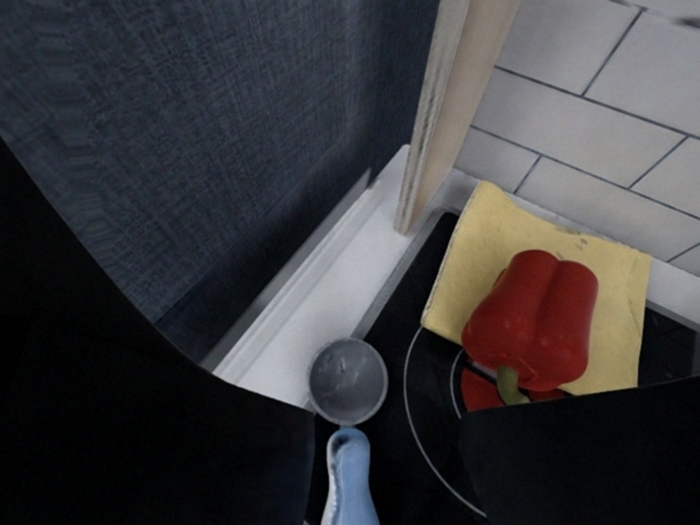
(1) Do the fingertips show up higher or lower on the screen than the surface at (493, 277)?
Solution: lower
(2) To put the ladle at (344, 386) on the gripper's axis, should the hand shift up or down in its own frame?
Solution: down
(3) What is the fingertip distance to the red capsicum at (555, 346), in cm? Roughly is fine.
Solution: 7
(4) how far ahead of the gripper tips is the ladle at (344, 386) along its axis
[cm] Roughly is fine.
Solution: 6
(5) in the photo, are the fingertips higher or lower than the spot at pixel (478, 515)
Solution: higher
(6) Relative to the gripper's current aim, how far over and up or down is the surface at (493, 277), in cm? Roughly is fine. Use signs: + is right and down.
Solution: (+7, -1)
